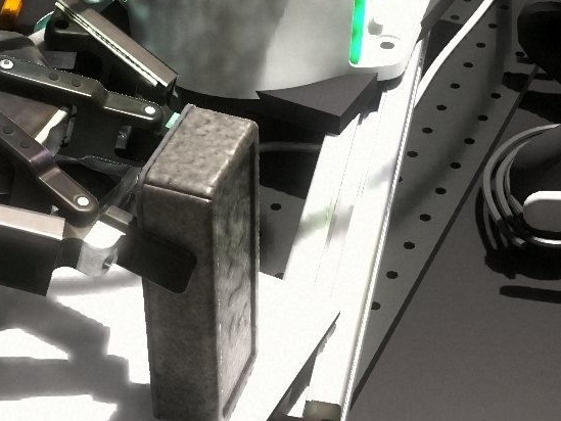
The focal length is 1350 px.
Of the screwdriver at column 9, row 5 and the grey rectangular block at column 200, row 370, the one farther from the camera is the screwdriver.
From the lens, the spot at column 92, row 28 is about 532 mm away.
The spot at column 483, row 51 and the grey rectangular block at column 200, row 370 sit about 411 mm from each other.
The scene depth at the spot at column 35, row 40 is 535 mm.
Subtracting the depth of the spot at column 45, row 242 from that of the spot at column 483, row 51 gives 404 mm.
